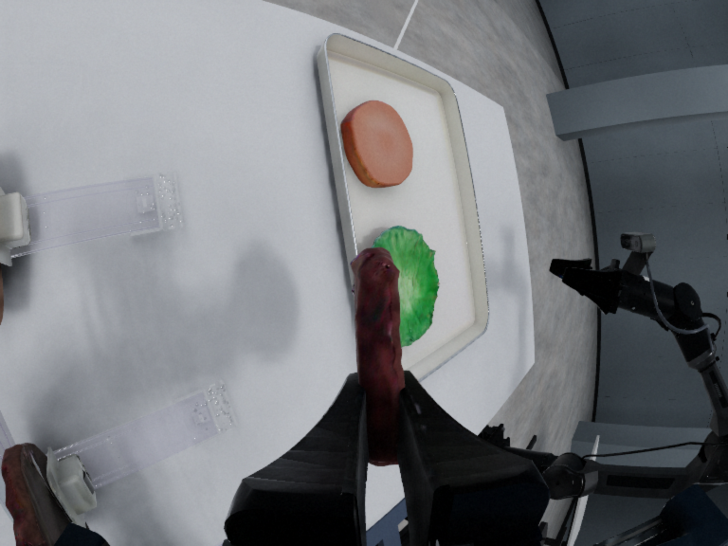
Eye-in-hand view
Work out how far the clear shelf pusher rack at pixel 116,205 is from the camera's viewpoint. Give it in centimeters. 17.7 centimetres.
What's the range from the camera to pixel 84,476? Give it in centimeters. 13.1 centimetres.
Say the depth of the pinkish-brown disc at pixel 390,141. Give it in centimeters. 34.6 centimetres.
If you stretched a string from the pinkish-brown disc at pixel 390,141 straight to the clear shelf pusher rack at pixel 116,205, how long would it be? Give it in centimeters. 26.3 centimetres.
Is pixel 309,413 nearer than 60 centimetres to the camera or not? Yes.
